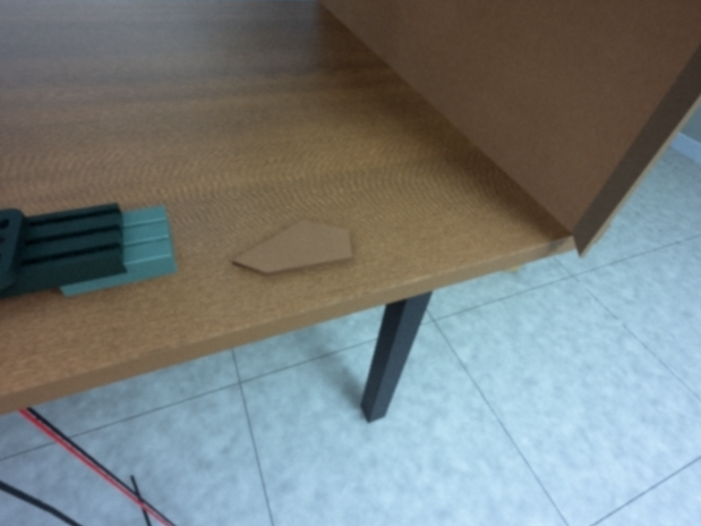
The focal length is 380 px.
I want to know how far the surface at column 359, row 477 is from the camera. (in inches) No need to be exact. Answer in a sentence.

Its depth is about 35 in.

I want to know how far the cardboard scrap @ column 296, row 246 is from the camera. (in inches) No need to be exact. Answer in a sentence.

Its depth is about 13 in.

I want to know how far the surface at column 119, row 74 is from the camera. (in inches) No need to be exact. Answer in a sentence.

Its depth is about 21 in.

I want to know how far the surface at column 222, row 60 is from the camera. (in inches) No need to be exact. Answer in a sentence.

Its depth is about 24 in.

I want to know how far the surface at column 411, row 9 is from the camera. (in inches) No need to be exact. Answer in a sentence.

Its depth is about 22 in.

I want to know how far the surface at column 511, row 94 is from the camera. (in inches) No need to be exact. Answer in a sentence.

Its depth is about 17 in.

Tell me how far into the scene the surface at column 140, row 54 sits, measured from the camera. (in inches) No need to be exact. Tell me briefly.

Somewhere near 23 in.

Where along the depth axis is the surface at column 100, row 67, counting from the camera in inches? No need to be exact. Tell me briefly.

About 22 in.

